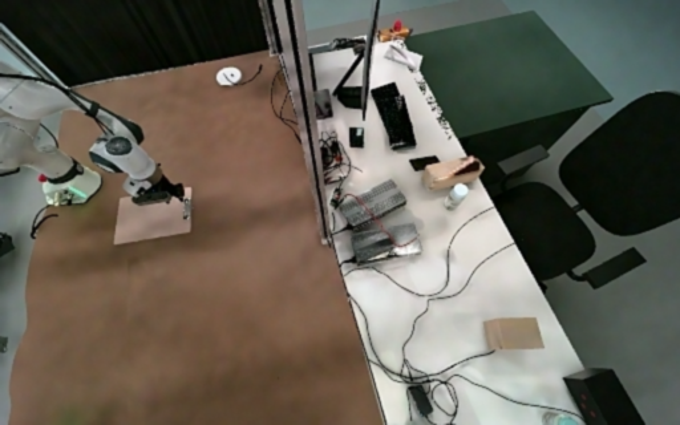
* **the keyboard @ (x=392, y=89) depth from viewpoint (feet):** 5
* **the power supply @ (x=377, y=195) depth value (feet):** 4
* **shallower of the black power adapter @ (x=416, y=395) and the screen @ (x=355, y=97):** black power adapter
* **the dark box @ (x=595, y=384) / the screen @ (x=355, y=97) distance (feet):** 5
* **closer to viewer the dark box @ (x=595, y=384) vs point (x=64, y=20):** dark box @ (x=595, y=384)
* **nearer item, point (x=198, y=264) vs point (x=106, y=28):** point (x=198, y=264)
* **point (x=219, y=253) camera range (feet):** 4
